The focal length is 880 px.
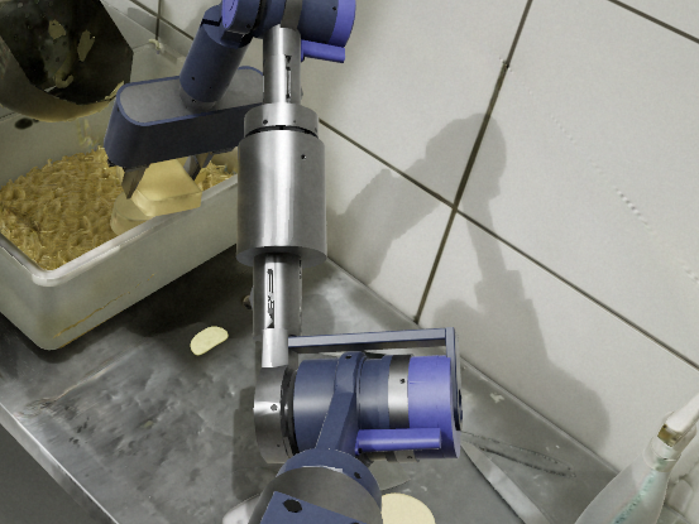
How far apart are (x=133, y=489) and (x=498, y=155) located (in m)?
0.559

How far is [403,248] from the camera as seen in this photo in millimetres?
1198

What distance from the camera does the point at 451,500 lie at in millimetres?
1031

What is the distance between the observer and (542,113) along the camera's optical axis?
0.972 metres

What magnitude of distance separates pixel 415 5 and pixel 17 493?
1153 mm

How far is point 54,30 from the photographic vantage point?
110.3 centimetres

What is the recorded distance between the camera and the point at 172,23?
1326mm

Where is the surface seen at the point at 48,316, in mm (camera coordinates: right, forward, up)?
(-350, 1022, -63)

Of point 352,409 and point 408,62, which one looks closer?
point 352,409

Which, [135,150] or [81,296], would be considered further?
[81,296]

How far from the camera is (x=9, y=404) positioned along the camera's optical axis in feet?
3.342

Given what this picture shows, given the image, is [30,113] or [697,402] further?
[30,113]

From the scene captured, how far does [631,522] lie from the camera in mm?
939

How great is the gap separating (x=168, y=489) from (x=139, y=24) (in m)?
0.755

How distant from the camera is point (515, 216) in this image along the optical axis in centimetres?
105.3

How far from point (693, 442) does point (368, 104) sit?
56.2 centimetres

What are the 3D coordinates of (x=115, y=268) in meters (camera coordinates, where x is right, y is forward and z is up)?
(-0.281, 1.058, -0.008)
